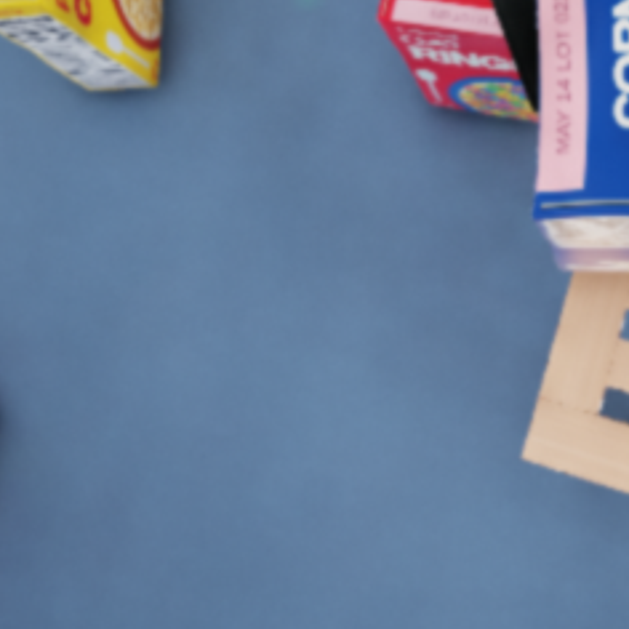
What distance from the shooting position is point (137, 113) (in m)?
0.608

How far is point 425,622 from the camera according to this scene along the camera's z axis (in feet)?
1.766

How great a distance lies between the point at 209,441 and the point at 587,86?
0.382 meters

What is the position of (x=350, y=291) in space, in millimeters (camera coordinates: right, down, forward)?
(19, -12, 564)

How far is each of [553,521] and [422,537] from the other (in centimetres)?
6.3

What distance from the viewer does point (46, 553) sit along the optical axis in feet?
1.957

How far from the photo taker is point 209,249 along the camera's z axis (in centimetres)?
58.8

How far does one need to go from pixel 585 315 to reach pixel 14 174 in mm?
378

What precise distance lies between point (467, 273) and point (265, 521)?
0.160 metres

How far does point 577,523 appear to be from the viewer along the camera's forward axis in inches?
20.57

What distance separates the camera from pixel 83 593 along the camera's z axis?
1.931ft

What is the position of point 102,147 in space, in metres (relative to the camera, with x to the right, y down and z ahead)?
(-0.118, -0.093, 0.612)

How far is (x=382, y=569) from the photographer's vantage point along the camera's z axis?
54.6 centimetres

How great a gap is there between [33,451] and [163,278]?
0.115 m

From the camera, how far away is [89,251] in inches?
23.92

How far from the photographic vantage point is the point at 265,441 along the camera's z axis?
569mm

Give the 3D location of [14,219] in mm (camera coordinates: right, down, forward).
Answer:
(-168, -54, 623)
